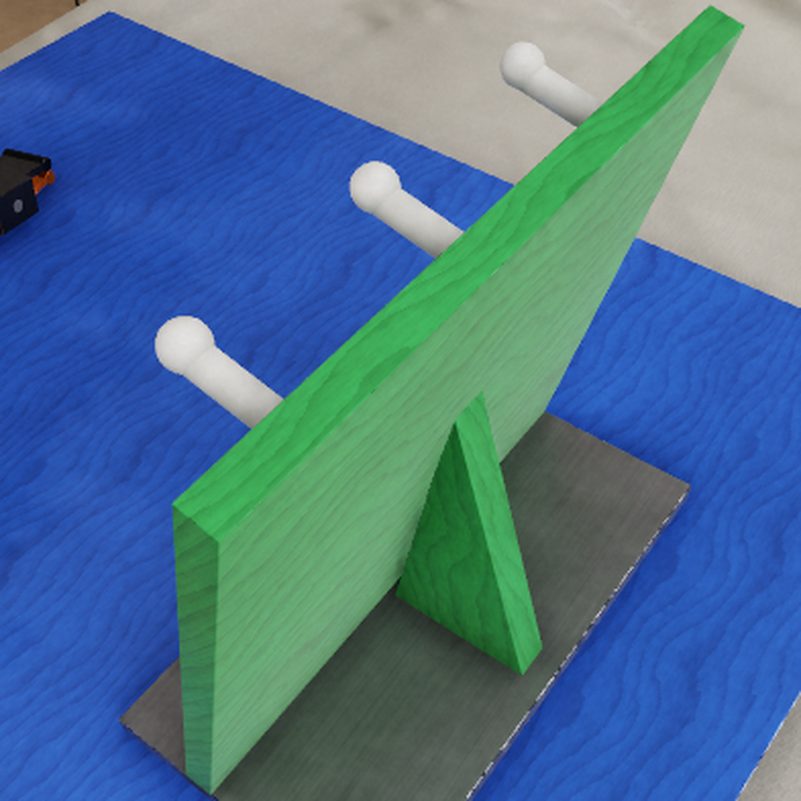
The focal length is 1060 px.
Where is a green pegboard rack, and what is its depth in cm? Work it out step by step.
Position in the image: (349, 571)
Opposite edges: (171, 767), (714, 6)
Size in the image = sqrt((714 - 171)**2 + (767 - 6)**2) = 935 px
Physical size ~ 23.2 cm
Depth = focal length * physical size / size in the image = 1060 * 23.2 / 935 = 26.3 cm
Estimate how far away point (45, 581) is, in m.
0.366
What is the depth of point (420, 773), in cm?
30.7
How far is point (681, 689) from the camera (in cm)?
33.0
